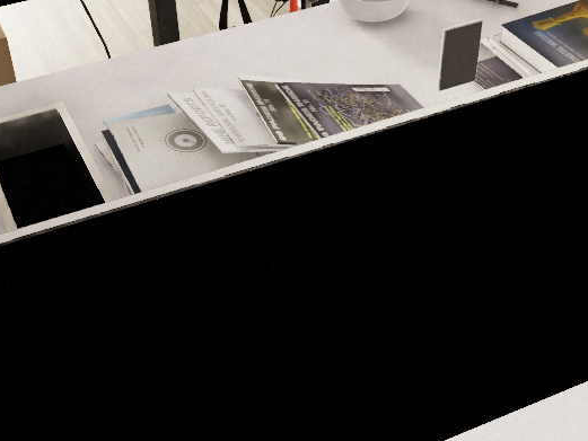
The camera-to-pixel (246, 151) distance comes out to 5 feet.
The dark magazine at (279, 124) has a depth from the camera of 5 feet.
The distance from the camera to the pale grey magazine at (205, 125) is 5 feet.
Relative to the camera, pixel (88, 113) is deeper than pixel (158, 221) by 1 foot.
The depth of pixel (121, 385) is 6 feet.
